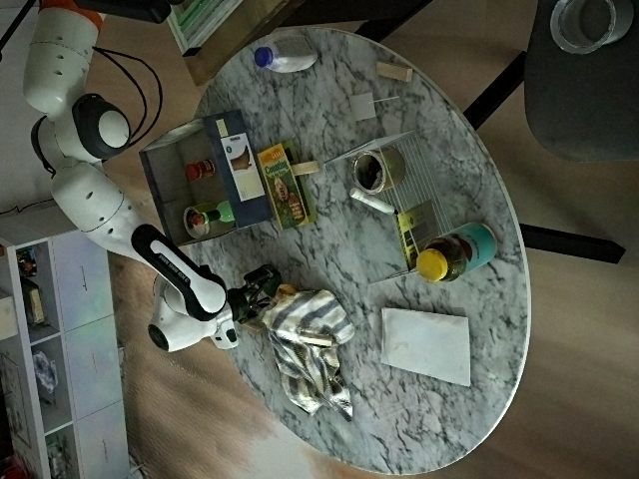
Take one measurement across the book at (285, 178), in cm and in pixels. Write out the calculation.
True size ≈ 19.0 cm
Edge pixels: (275, 145), (300, 225)
Apparent size = √((300 - 275)² + (225 - 145)²) = 84 px
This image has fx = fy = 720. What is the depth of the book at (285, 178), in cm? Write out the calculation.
Depth = focal length · true size / apparent size = 720 · 19.0 / 84 = 162.9 cm
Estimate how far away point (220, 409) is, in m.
3.568
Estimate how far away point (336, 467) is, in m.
3.041
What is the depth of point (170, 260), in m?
1.427
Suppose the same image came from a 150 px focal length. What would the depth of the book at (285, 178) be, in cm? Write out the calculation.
Depth = focal length · true size / apparent size = 150 · 19.0 / 84 = 33.9 cm
